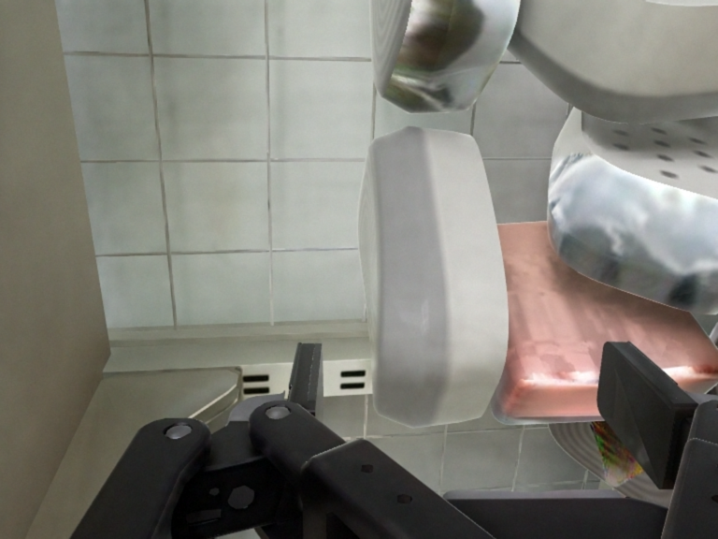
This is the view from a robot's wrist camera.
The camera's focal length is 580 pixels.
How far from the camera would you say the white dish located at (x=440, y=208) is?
Roughly 227 mm from the viewpoint.
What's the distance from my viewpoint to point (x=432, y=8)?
About 217 mm from the camera.
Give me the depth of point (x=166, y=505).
Approximately 91 mm.
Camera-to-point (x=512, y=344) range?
It's about 235 mm away.
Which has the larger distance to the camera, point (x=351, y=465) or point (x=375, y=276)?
Point (x=375, y=276), by depth.
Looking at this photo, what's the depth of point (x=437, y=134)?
It's about 260 mm away.
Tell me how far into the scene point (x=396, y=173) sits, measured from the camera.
That's 243 mm.
